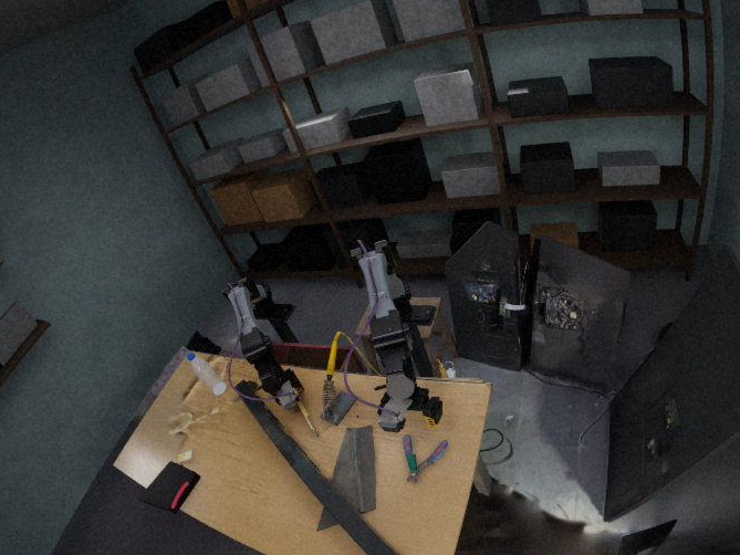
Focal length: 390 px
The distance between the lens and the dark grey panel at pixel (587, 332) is 165 cm.
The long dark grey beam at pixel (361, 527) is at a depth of 76 cm.
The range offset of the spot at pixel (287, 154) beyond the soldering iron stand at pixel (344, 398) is 135 cm.
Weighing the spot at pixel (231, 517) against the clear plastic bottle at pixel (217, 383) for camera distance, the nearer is the spot at pixel (231, 517).
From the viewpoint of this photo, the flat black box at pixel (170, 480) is 105 cm away.
